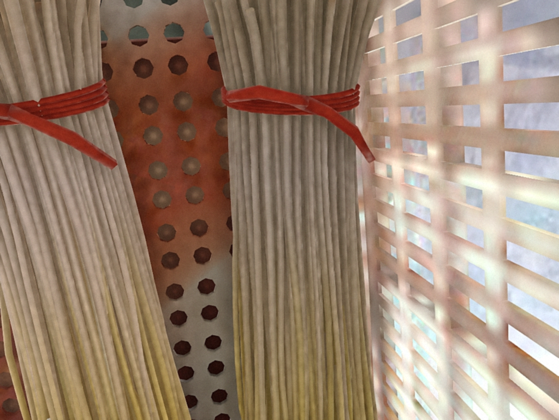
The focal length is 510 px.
The straight-line distance between the white plastic basket located at 439,27 and pixel 83,319 is 0.222 meters.
Relative to the camera, pixel 35,376 sits at a depth of 0.274 meters.
Along the camera's viewing axis, pixel 41,104 is 0.232 meters out.
Relative to the camera, the white plastic basket located at 439,27 sits at a depth of 0.215 meters.
Between pixel 108,194 and pixel 555,244, the one that lies farther from the camera is pixel 108,194.
Seen from the camera, pixel 470,45 lies at a depth of 0.192 meters.
